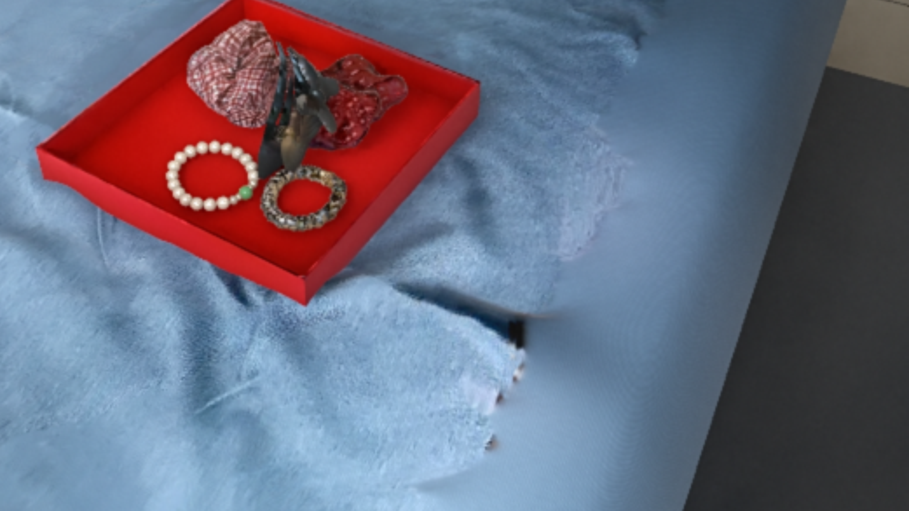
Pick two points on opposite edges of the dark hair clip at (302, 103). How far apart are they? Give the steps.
Real span ≈ 8.2 cm
Opposite edges: (292, 172), (309, 62)
Span in the image = √((309 − 292)² + (172 − 62)²) = 111 px
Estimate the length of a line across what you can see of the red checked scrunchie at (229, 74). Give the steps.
Real span ≈ 6.8 cm
Opposite edges: (211, 107), (273, 45)
Span in the image = √((273 − 211)² + (107 − 45)²) = 88 px
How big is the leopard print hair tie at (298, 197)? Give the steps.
Real span ≈ 5.9 cm
Opposite edges: (263, 190), (341, 206)
Span in the image = √((341 − 263)² + (206 − 190)²) = 80 px
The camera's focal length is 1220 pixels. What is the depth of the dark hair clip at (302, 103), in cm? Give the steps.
Depth = focal length × real span ÷ span in the image = 1220 × 8.2 ÷ 111 = 90.1 cm
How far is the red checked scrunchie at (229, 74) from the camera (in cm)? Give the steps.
Depth = focal length × real span ÷ span in the image = 1220 × 6.8 ÷ 88 = 94.3 cm
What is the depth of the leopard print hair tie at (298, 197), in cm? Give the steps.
Depth = focal length × real span ÷ span in the image = 1220 × 5.9 ÷ 80 = 90.0 cm
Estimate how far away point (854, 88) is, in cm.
131.4
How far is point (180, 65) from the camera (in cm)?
100.0
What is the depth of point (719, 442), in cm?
100.3
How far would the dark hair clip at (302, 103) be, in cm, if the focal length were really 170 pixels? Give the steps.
Depth = focal length × real span ÷ span in the image = 170 × 8.2 ÷ 111 = 12.6 cm
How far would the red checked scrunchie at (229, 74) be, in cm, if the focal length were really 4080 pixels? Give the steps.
Depth = focal length × real span ÷ span in the image = 4080 × 6.8 ÷ 88 = 315.3 cm
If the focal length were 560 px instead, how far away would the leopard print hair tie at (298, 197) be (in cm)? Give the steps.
Depth = focal length × real span ÷ span in the image = 560 × 5.9 ÷ 80 = 41.3 cm
